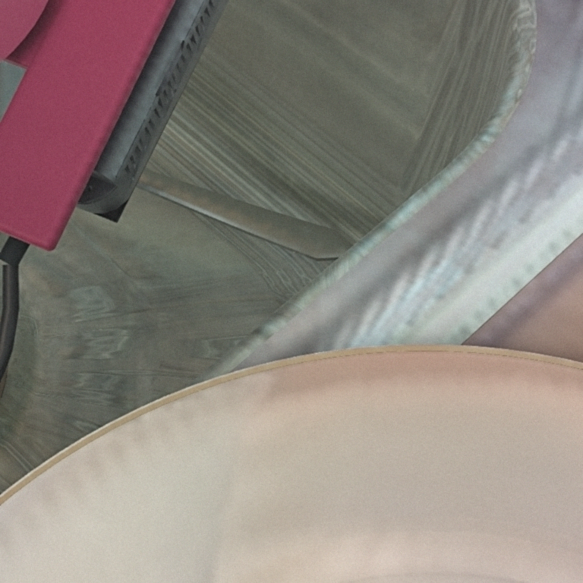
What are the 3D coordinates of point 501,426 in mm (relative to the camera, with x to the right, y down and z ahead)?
(46, 30, 321)

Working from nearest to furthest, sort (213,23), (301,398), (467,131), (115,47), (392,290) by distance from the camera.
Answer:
(301,398) < (392,290) < (115,47) < (213,23) < (467,131)

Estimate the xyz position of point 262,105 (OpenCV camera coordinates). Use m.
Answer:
(-0.012, -0.076, 0.593)

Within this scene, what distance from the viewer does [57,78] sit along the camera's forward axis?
1.272 feet

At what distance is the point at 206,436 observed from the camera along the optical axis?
31.8 cm

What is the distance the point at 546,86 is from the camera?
1.299 feet

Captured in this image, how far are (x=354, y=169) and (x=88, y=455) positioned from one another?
0.278 m

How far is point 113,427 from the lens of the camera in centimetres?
31.7

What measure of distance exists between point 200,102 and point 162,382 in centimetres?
12.6

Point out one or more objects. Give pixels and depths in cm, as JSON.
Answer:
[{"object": "silver utensil", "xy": [280, 227], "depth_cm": 55.0}]

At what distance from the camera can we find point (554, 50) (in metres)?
0.403

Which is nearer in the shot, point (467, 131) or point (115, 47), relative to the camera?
point (115, 47)

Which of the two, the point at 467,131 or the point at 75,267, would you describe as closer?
the point at 467,131

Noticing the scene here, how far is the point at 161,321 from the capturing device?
0.579 m

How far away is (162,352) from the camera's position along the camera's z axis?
0.571m

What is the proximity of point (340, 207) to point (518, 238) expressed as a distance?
8.73 inches

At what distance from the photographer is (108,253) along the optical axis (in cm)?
59.6

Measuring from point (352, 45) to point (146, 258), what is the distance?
132mm
